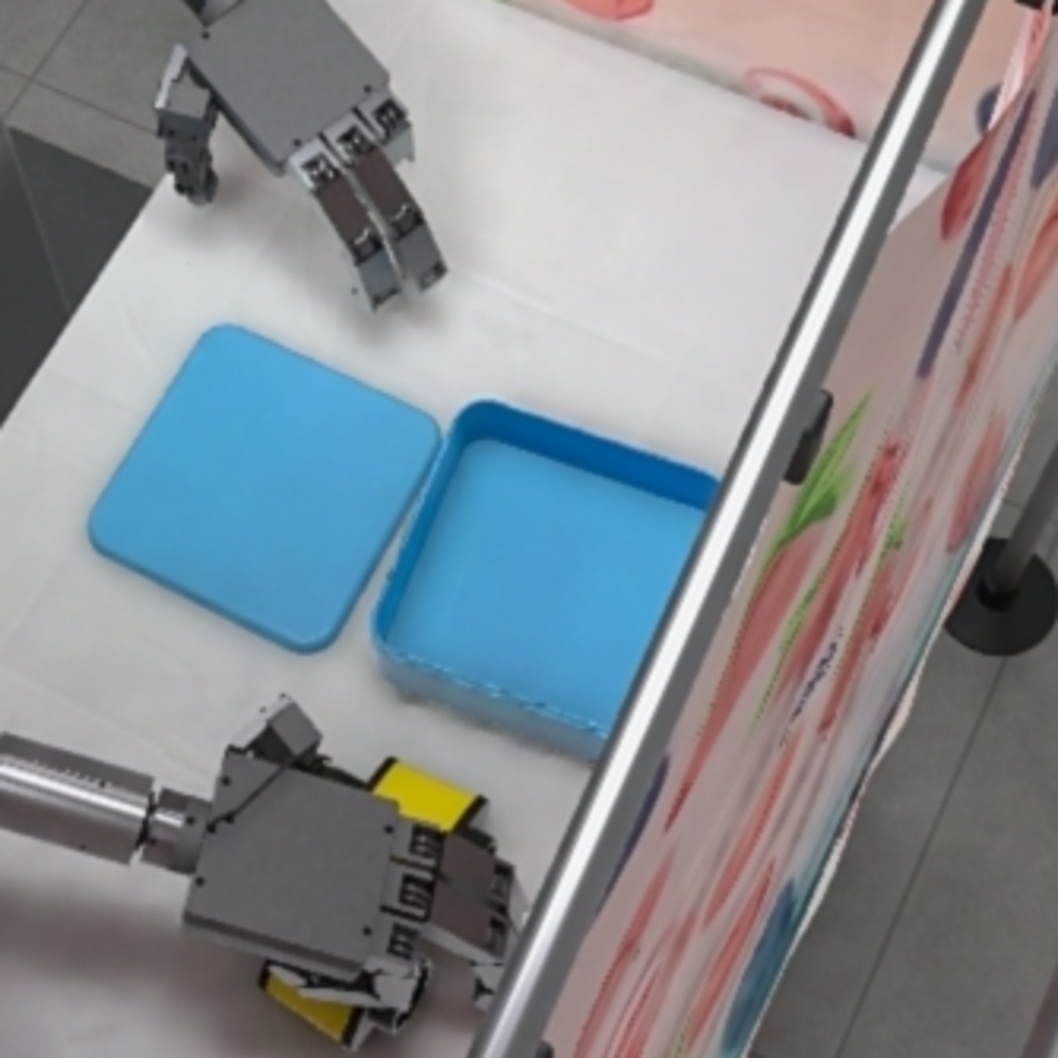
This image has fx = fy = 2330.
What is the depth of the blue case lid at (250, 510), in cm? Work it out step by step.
Actual size ≈ 18.9 cm
Edges: (201, 607), (326, 365)
Size in the image = sqrt((326 - 201)^2 + (607 - 365)^2) = 272 px
Depth = focal length * actual size / size in the image = 2330 * 18.9 / 272 = 161.9 cm
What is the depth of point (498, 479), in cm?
155.1
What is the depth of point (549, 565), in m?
1.519
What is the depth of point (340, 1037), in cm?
135.6
